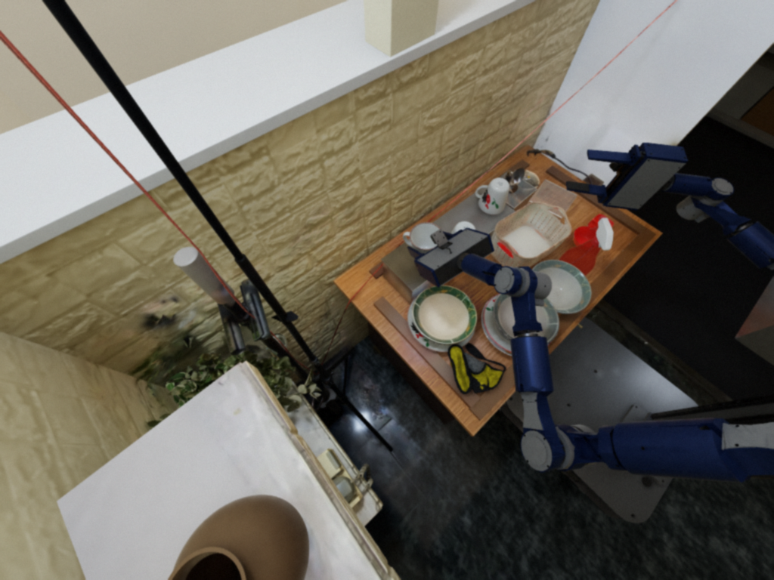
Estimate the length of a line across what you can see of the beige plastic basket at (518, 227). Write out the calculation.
Real size ≈ 25.0 cm
Opposite edges: (494, 257), (564, 210)
Size in pixels = √((564 − 494)² + (257 − 210)²) = 84 px
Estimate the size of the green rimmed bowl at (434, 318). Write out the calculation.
Real size ≈ 17.6 cm
Opposite edges: (412, 315), (476, 315)
Size in pixels = 476 − 412 = 64 px
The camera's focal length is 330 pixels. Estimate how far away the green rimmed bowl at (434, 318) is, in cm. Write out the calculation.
Distance from the camera = focal length × real size ÷ size in pixels = 330 × 17.6 ÷ 64 = 90.8 cm
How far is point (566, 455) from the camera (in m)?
0.512
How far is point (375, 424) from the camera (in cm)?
147.7
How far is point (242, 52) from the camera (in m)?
0.613
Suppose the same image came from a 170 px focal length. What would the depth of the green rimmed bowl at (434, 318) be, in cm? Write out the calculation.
Distance from the camera = focal length × real size ÷ size in pixels = 170 × 17.6 ÷ 64 = 46.8 cm
